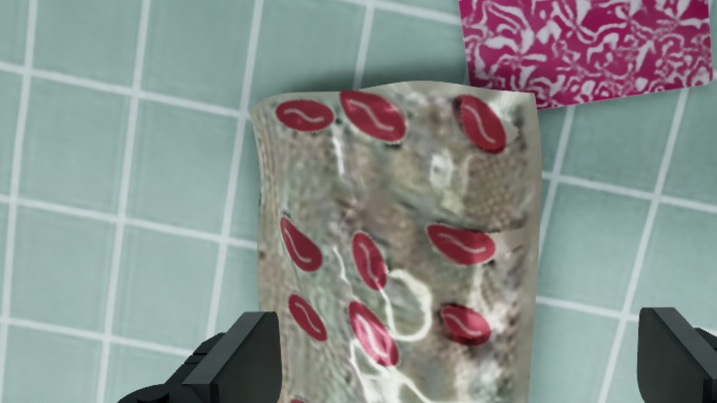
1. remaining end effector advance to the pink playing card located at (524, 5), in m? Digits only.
0.079
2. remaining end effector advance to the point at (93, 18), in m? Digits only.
0.077
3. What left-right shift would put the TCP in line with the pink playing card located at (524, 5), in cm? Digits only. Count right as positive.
2.3
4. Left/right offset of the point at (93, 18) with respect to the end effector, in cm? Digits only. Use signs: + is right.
-12.8
